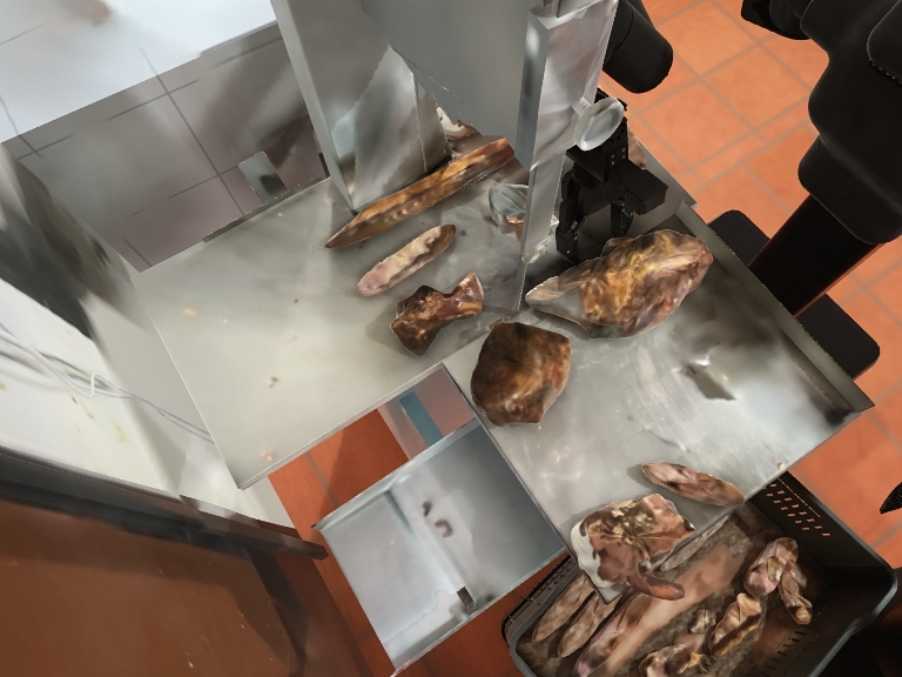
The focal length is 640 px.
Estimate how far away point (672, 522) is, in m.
0.862
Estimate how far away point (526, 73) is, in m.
0.487
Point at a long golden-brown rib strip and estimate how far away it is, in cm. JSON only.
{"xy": [396, 209], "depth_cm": 105.5}
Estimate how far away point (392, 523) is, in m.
1.005
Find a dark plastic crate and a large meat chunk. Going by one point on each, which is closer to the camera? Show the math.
Dark plastic crate: pixel (863, 575), depth ≈ 119.9 cm
Large meat chunk: pixel (634, 290), depth ≈ 93.4 cm
Comparison: 93.4 < 119.9
Closer to the camera: large meat chunk
